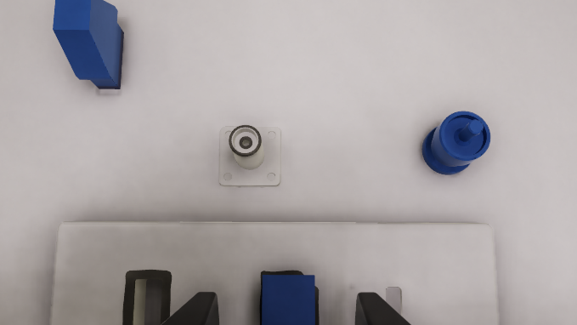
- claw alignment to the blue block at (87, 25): Left: 49 mm / up: 58 mm.
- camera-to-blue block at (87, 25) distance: 116 mm.
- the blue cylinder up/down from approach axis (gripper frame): Up: 30 mm.
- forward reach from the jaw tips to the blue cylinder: 31 mm.
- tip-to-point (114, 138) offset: Left: 51 mm / up: 27 mm / forward: 47 mm.
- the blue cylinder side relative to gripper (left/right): Right.
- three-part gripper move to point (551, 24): Right: 81 mm / up: 56 mm / forward: 67 mm.
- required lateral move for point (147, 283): Left.
